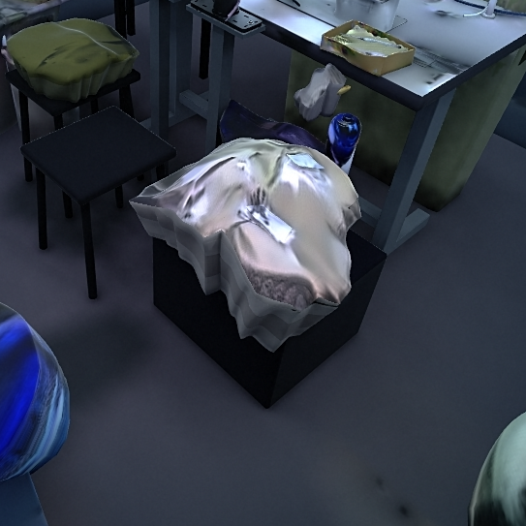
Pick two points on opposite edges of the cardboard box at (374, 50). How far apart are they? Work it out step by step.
Real span ≈ 20.0 cm
Edges: (331, 30), (406, 66)
Apparent span = √((406 - 331)² + (66 - 30)²) = 83 px
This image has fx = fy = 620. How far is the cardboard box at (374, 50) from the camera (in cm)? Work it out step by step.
Depth = focal length × real span / apparent span = 620 × 20.0 / 83 = 149.4 cm
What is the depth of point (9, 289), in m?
1.916
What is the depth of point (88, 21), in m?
2.016
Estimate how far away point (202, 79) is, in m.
2.790
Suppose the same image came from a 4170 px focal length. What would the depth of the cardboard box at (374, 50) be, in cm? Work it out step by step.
Depth = focal length × real span / apparent span = 4170 × 20.0 / 83 = 1004.8 cm
